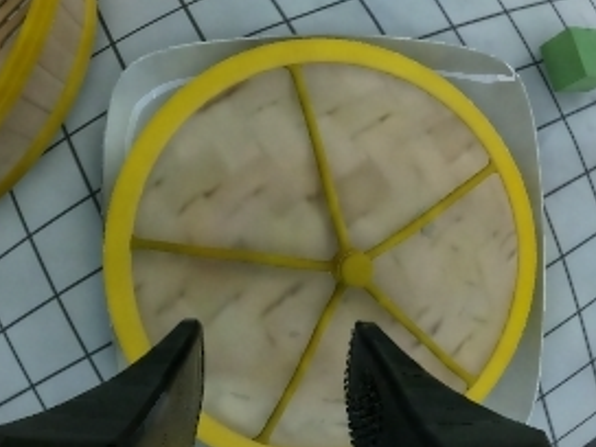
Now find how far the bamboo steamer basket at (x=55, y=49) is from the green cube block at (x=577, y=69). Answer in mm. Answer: It's about 292 millimeters.
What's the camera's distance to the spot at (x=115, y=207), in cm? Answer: Depth: 18.4 centimeters.
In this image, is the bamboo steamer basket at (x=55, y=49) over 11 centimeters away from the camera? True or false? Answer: True.
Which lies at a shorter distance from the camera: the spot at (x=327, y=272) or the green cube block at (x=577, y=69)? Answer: Closer: the spot at (x=327, y=272)
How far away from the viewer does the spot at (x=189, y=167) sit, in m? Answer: Estimated at 0.186 meters.
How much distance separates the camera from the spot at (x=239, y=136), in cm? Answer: I'd estimate 18.6 centimeters.
